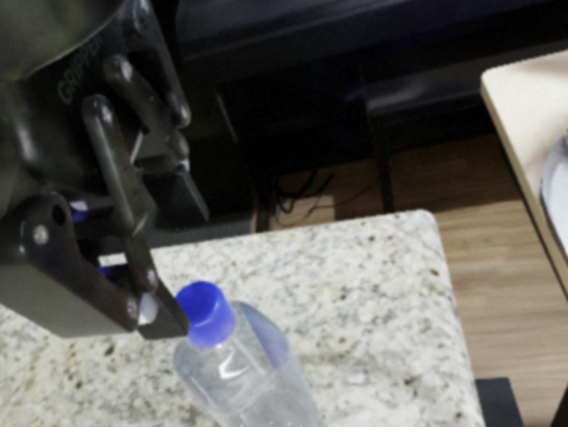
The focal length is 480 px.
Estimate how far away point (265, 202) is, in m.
1.817
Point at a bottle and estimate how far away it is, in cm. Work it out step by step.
Pixel: (262, 408)
Opposite edges: (216, 420), (292, 351)
Apparent span = sqrt((292 - 216)^2 + (420 - 351)^2) = 103 px
Actual span: about 6.0 cm
Distance = focal length * actual span / apparent span = 480 * 6.0 / 103 = 28.0 cm
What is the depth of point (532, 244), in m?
1.436
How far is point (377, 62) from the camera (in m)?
1.401
